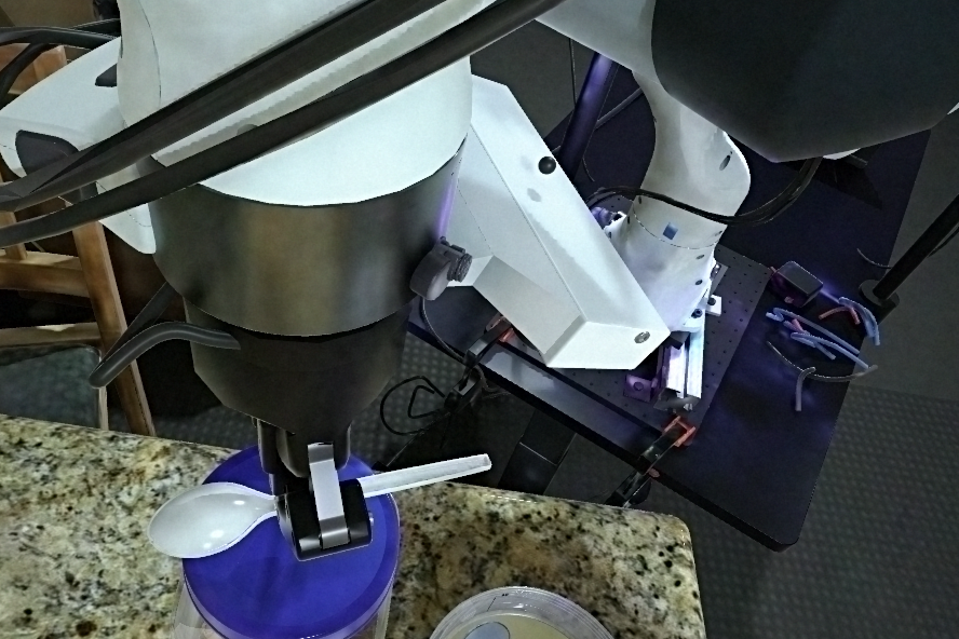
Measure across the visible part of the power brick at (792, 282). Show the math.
Actual size ≈ 6.5 cm
Edge pixels: (776, 270), (813, 297)
Size in the image = √((813 − 776)² + (297 − 270)²) = 46 px
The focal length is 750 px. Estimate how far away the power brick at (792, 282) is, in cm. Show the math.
Distance = focal length × actual size / size in the image = 750 × 6.5 / 46 = 106.0 cm
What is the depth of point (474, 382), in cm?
102.5
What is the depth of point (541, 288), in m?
0.215
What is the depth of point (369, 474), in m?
0.414
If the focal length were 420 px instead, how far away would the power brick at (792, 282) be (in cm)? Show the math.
Distance = focal length × actual size / size in the image = 420 × 6.5 / 46 = 59.3 cm
